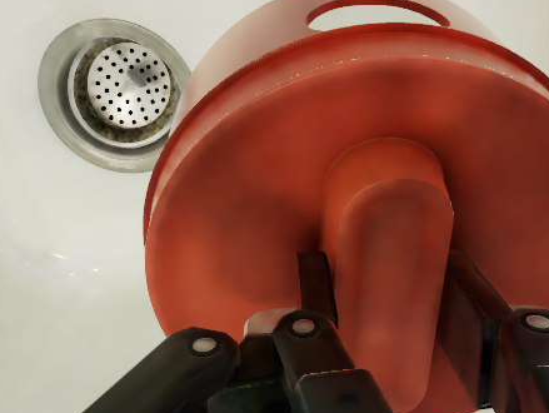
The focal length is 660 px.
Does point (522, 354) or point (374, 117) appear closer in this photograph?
point (522, 354)

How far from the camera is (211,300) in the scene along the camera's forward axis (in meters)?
0.176

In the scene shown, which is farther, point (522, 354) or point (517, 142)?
point (517, 142)

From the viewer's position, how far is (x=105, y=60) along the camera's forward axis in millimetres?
464

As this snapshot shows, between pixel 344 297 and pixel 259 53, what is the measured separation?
0.201 ft

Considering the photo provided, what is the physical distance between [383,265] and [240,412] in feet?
0.180

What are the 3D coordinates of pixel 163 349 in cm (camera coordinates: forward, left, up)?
(11.5, 2.0, -2.5)

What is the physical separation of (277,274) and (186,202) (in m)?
0.033

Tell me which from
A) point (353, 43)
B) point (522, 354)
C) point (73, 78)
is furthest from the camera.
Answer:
point (73, 78)

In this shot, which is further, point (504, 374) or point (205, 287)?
point (205, 287)

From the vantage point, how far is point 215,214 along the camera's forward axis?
16.0cm

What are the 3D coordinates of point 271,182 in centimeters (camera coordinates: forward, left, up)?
(15.6, 0.1, 0.6)

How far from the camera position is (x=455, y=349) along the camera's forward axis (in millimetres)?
150

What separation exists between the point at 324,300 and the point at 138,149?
361 millimetres

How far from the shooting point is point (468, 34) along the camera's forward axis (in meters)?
0.148

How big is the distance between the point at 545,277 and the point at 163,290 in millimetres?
99

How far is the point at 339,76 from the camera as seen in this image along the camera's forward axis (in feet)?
0.453

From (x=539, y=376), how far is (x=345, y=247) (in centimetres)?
5.6

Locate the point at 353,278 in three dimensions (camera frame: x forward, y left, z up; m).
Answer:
(0.155, -0.018, -0.017)

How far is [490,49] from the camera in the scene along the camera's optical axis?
0.150m

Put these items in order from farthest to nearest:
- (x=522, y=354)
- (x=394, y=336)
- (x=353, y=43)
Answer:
(x=394, y=336), (x=353, y=43), (x=522, y=354)

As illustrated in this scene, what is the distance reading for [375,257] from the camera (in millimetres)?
154

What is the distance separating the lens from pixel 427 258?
152mm
